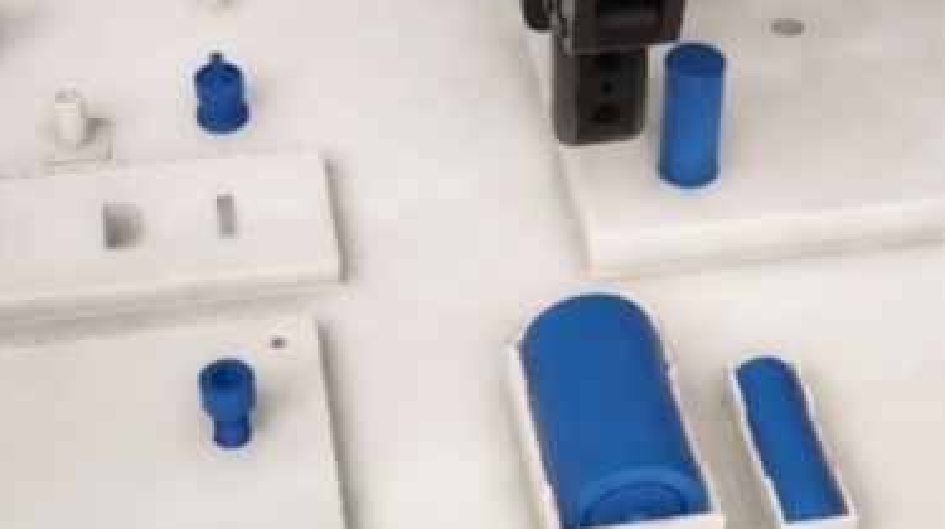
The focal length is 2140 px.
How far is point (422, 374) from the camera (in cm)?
53.5
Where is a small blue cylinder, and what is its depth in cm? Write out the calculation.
Pixel: (230, 381)
Edges: (228, 358), (228, 448)
Size in the image = 448 - 358 = 90 px
Real size ≈ 2.2 cm
Depth = focal length × real size / size in the image = 2140 × 2.2 / 90 = 52.3 cm
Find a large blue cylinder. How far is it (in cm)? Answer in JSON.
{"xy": [593, 444], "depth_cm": 47.7}
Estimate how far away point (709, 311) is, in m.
0.556
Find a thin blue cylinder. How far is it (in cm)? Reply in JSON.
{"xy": [777, 439], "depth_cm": 50.4}
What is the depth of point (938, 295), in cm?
56.4
